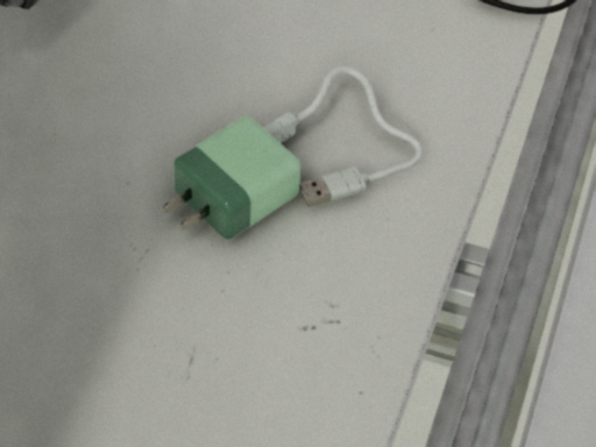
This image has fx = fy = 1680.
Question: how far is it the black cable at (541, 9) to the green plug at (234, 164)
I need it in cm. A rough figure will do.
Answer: 20 centimeters

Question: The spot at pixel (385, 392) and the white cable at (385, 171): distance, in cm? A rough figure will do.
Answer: 12 centimeters

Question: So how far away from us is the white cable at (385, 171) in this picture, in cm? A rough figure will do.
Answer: 80 centimeters

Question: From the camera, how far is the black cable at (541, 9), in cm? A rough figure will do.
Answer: 87 centimeters

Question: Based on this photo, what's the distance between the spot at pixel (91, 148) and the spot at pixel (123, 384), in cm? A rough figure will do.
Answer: 14 centimeters

